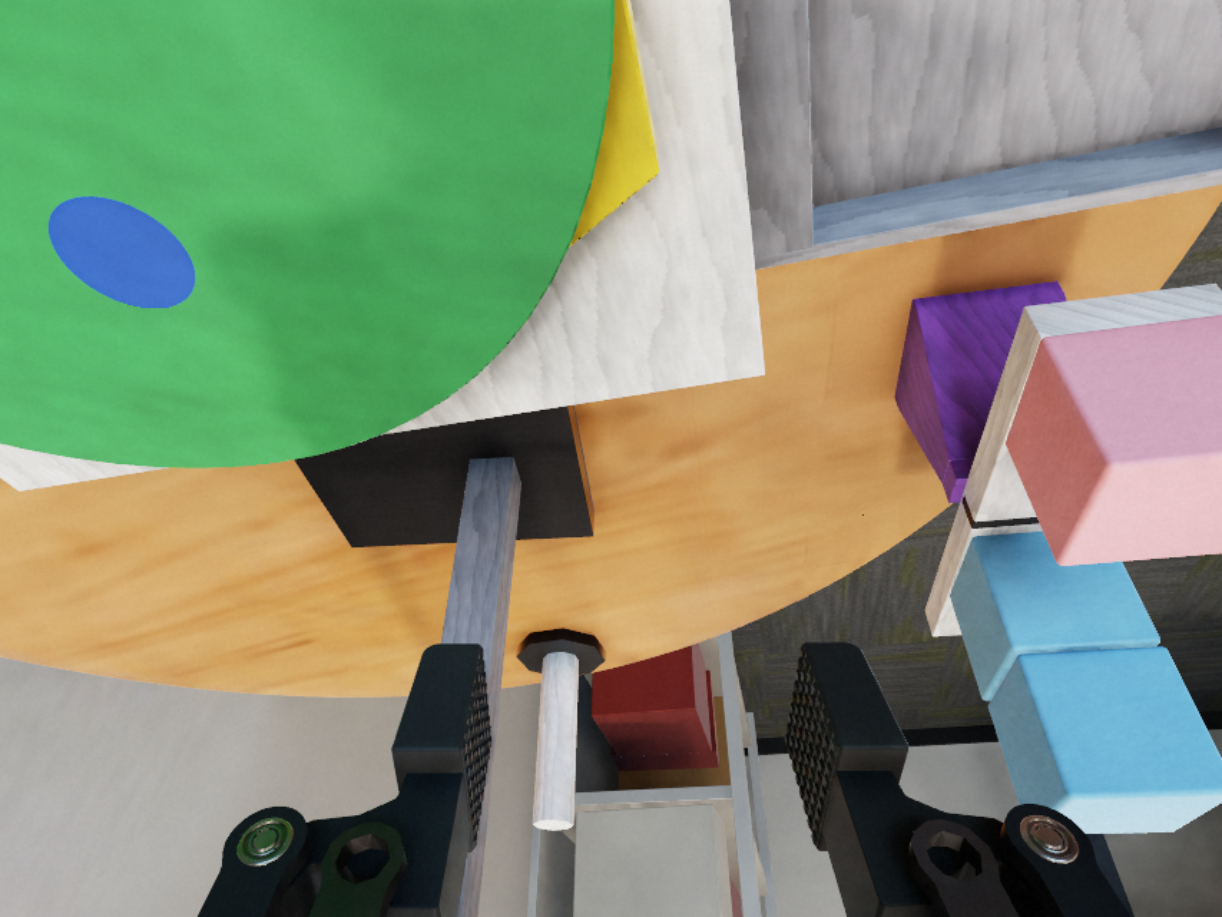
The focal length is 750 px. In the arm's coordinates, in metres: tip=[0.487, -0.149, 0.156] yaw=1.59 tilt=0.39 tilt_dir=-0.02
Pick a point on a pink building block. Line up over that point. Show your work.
Pink building block: pixel (1105, 442)
Going straight down, the gripper lands at: (630, 191)
Gap right in the image ≈ 0.072 m
Gap up in the image ≈ 0.009 m (as if seen from straight overhead; perspective puts the point's pixel below the landing spot)
Image right, in the arm's axes = (cos(yaw), sin(yaw)) = (cos(1.59), sin(1.59)) = (-0.019, 1.000)
Image up, in the arm's axes = (-sin(yaw), cos(yaw)) = (-1.000, -0.019)
Move = gap right × image right + gap up × image up = 0.072 × (-0.019, 1.000) + 0.009 × (-1.000, -0.019) = (-0.010, 0.072) m
Target = tip + move = (0.487, -0.149) + (-0.010, 0.072) = (0.477, -0.077) m
Distance to move = √((-0.010)² + 0.072²) = 0.073 m
Already lined up (within 0.02 m)? 0.073 ≥ 0.02, so no
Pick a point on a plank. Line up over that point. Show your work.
Plank: pixel (987, 482)
Going straight down, the gripper lands at: (630, 191)
Gap right in the image ≈ 0.079 m
Gap up in the image ≈ -0.034 m
Image right, in the arm's axes = (cos(yaw), sin(yaw)) = (cos(1.59), sin(1.59)) = (-0.019, 1.000)
Image up, in the arm's axes = (-sin(yaw), cos(yaw)) = (-1.000, -0.019)
Move = gap right × image right + gap up × image up = 0.079 × (-0.019, 1.000) + (-0.034) × (-1.000, -0.019) = (0.032, 0.080) m
Target = tip + move = (0.487, -0.149) + (0.032, 0.080) = (0.519, -0.069) m
Distance to move = √(0.032² + 0.080²) = 0.086 m
Already lined up (within 0.02 m)? 0.086 ≥ 0.02, so no
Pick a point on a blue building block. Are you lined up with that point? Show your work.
Blue building block: pixel (1010, 589)
Going straight down, the gripper lands at: (630, 191)
Gap right in the image ≈ 0.088 m
Gap up in the image ≈ -0.054 m
Image right, in the arm's axes = (cos(yaw), sin(yaw)) = (cos(1.59), sin(1.59)) = (-0.019, 1.000)
Image up, in the arm's axes = (-sin(yaw), cos(yaw)) = (-1.000, -0.019)
Move = gap right × image right + gap up × image up = 0.088 × (-0.019, 1.000) + (-0.054) × (-1.000, -0.019) = (0.052, 0.089) m
Target = tip + move = (0.487, -0.149) + (0.052, 0.089) = (0.539, -0.060) m
Distance to move = √(0.052² + 0.089²) = 0.103 m
Lined up (within 0.02 m)? 0.103 ≥ 0.02, so no
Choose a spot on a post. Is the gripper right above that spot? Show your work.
Post: pixel (553, 813)
Going straight down, the gripper lands at: (630, 191)
Gap right in the image ≈ -0.024 m
Gap up in the image ≈ -0.237 m
Image right, in the arm's axes = (cos(yaw), sin(yaw)) = (cos(1.59), sin(1.59)) = (-0.019, 1.000)
Image up, in the arm's axes = (-sin(yaw), cos(yaw)) = (-1.000, -0.019)
Move = gap right × image right + gap up × image up = -0.024 × (-0.019, 1.000) + (-0.237) × (-1.000, -0.019) = (0.237, -0.019) m
Target = tip + move = (0.487, -0.149) + (0.237, -0.019) = (0.724, -0.168) m
Distance to move = √(0.237² + (-0.019)²) = 0.238 m
Lined up (within 0.02 m)? 0.238 ≥ 0.02, so no
